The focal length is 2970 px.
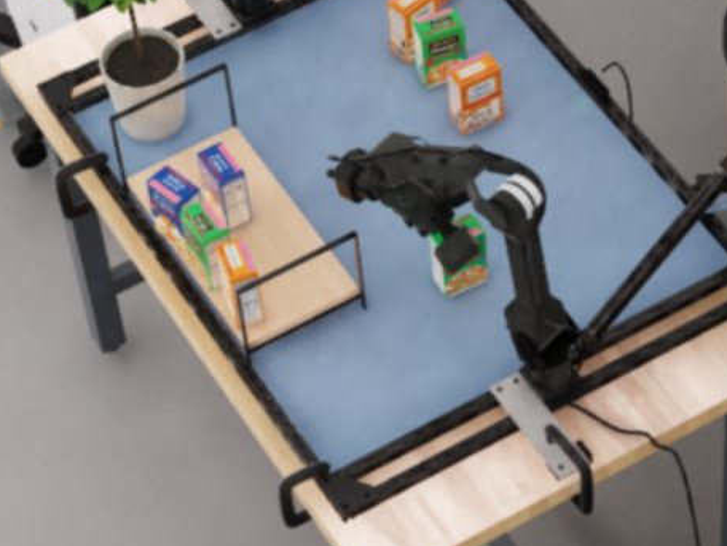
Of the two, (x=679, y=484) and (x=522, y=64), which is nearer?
(x=522, y=64)

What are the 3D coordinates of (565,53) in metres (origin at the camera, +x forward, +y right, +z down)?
(4.831, 0.328, -0.357)

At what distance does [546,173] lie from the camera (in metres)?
4.69

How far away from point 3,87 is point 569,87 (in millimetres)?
1538

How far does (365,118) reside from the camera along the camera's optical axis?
4790 mm

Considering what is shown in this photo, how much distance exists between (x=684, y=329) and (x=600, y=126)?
435 mm

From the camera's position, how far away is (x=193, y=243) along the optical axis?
4.50 m

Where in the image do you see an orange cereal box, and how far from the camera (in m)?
(466, 93), 4.679 m

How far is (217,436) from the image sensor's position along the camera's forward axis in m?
5.35

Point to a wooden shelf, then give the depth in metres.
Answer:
(300,257), 4.387 metres

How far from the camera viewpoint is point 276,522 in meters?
5.23

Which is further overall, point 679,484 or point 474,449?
point 679,484

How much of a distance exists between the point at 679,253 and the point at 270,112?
72.0 cm

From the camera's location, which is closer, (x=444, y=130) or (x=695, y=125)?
(x=444, y=130)

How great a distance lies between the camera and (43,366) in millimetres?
5480

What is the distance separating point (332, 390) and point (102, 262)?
3.121 ft

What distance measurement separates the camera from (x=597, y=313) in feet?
14.52

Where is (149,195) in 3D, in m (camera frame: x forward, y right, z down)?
(4.552, -0.328, -0.118)

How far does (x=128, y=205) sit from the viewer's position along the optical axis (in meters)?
4.70

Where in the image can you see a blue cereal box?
(223, 190)
